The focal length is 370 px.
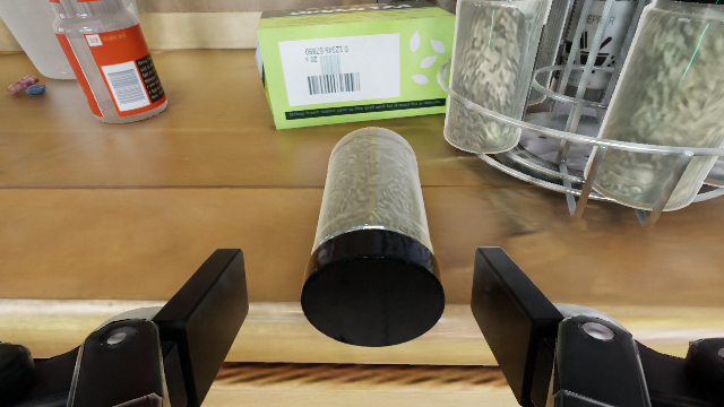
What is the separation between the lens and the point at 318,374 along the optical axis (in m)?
0.237

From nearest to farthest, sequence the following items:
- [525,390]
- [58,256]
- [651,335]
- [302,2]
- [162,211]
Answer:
1. [525,390]
2. [651,335]
3. [58,256]
4. [162,211]
5. [302,2]

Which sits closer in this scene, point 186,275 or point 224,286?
point 224,286

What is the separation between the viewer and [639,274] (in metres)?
0.151

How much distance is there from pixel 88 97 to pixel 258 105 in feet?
0.397

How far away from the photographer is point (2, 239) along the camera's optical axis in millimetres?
177

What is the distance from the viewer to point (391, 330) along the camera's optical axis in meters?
0.121

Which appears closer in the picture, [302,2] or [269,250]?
[269,250]

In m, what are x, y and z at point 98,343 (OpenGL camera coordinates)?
(-0.043, -0.023, -0.060)

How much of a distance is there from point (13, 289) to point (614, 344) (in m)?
0.207

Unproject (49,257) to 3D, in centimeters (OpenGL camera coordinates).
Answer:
(-14.2, -2.4, -16.6)

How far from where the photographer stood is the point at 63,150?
0.249 m

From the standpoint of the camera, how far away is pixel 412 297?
0.363 feet

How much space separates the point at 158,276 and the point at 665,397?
0.545 feet

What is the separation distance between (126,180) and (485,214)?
0.206 metres

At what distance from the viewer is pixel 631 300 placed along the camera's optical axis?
14.1cm

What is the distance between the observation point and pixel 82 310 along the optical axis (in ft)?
0.474
